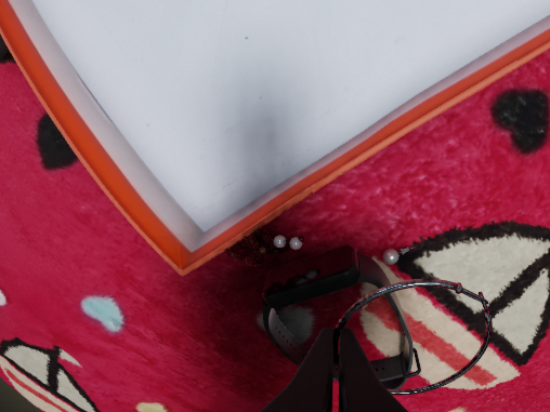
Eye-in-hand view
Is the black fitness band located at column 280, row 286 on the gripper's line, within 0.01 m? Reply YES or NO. NO.
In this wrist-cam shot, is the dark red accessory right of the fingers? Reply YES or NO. NO.
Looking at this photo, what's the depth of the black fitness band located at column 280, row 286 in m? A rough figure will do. I'd estimate 0.16 m.
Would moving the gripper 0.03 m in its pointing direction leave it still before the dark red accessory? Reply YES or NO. YES.
